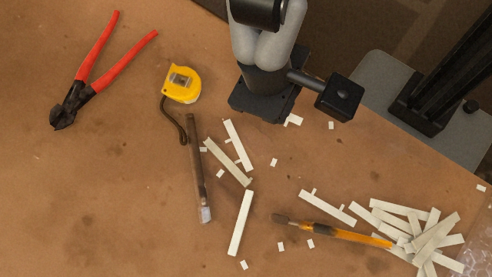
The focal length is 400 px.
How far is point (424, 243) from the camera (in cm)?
51.5
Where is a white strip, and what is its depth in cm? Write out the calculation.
Pixel: (227, 126)
Endpoints: (223, 121), (247, 172)
Size in the image = sqrt((247 - 223)**2 + (172 - 121)**2) = 56 px
Actual size ~ 8.6 cm
Depth = focal length * actual size / size in the image = 400 * 8.6 / 56 = 61.4 cm
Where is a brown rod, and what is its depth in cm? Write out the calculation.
Pixel: (196, 165)
Endpoints: (188, 113), (206, 224)
Size in the image = sqrt((206 - 188)**2 + (224 - 113)**2) = 112 px
Actual size ~ 16.6 cm
Depth = focal length * actual size / size in the image = 400 * 16.6 / 112 = 59.3 cm
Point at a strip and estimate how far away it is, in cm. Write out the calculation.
Pixel: (397, 220)
Endpoints: (372, 210), (411, 230)
Size in the image = sqrt((411 - 372)**2 + (230 - 210)**2) = 44 px
Actual size ~ 5.8 cm
Depth = focal length * actual size / size in the image = 400 * 5.8 / 44 = 52.7 cm
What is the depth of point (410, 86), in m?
1.17
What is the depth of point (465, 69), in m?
0.88
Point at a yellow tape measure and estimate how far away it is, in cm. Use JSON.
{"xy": [185, 78], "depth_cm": 59.7}
